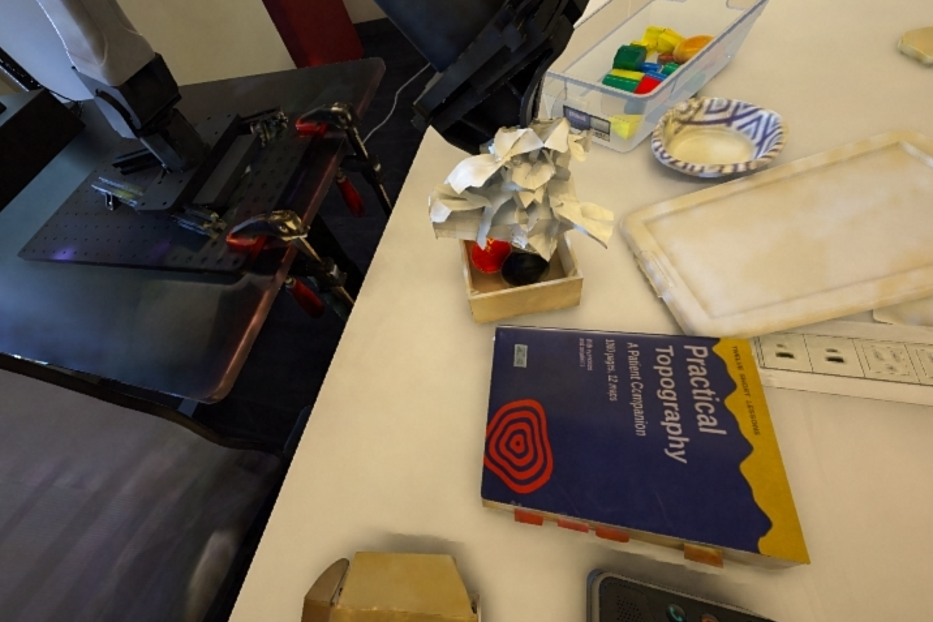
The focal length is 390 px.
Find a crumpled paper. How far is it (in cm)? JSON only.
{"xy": [497, 180], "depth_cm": 28.6}
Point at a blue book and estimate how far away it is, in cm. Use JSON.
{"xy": [611, 467], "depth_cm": 34.5}
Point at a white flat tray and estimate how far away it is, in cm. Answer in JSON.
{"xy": [807, 211], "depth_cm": 44.4}
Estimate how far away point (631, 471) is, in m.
0.340
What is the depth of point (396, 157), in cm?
197.7
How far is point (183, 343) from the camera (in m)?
0.430
